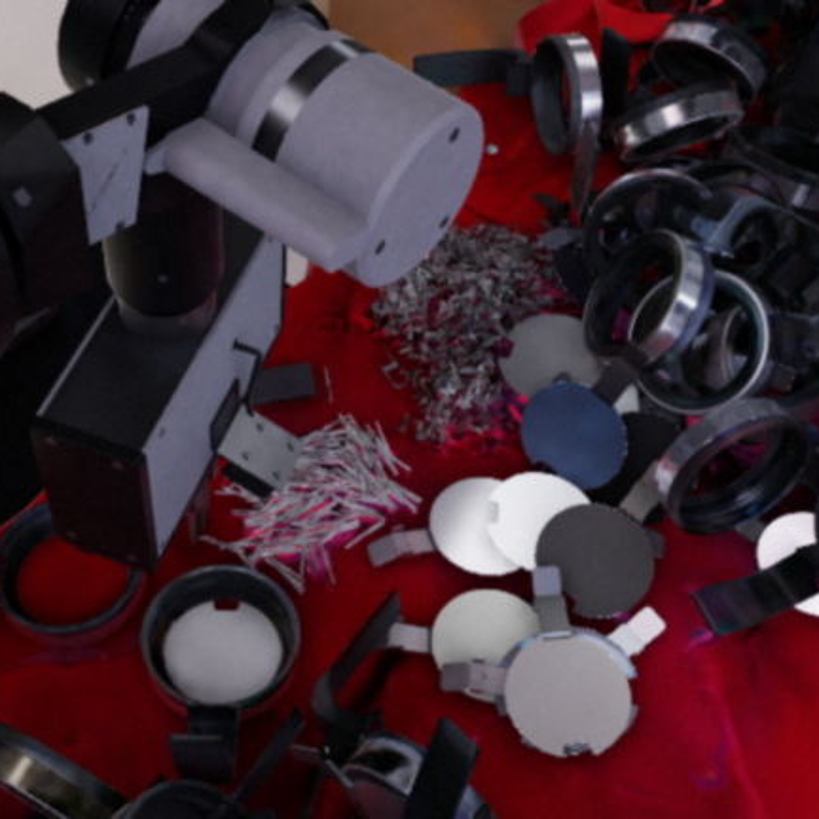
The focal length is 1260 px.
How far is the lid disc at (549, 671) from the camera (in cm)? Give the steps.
Physical size ~ 5.0 cm
Endpoints: (504, 699), (595, 643)
Size in pixels = sqrt((595 - 504)**2 + (699 - 643)**2) = 107 px
Distance from the camera = focal length * physical size / size in pixels = 1260 * 5.0 / 107 = 58.9 cm
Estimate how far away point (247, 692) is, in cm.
57.6
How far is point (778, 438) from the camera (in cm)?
60.6
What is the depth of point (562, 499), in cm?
63.0
